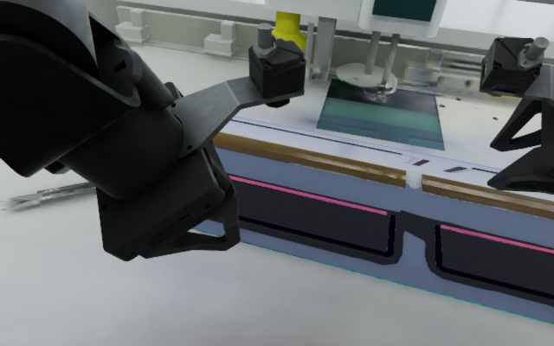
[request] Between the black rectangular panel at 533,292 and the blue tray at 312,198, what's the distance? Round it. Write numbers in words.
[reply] twenty-four centimetres
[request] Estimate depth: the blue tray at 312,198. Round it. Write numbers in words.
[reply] forty-six centimetres
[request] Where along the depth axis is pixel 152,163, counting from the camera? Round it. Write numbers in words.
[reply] nineteen centimetres
